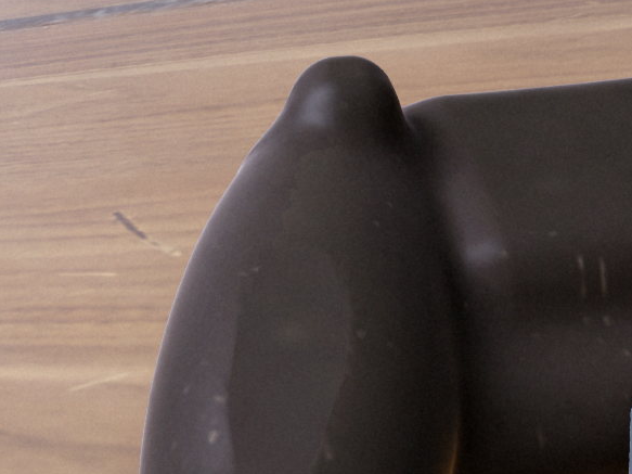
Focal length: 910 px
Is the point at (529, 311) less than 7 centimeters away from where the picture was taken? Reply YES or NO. NO.
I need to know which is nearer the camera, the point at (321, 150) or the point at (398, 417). The point at (398, 417).
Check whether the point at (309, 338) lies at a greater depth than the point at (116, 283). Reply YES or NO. NO.
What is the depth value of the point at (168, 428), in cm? Around 10.3 centimeters.
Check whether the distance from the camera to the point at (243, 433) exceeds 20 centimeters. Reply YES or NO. NO.
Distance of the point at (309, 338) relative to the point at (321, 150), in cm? Around 4.0 centimeters.
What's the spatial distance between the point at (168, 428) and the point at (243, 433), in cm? Around 1.1 centimeters.
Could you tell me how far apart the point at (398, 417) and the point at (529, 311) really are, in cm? Around 4.2 centimeters.
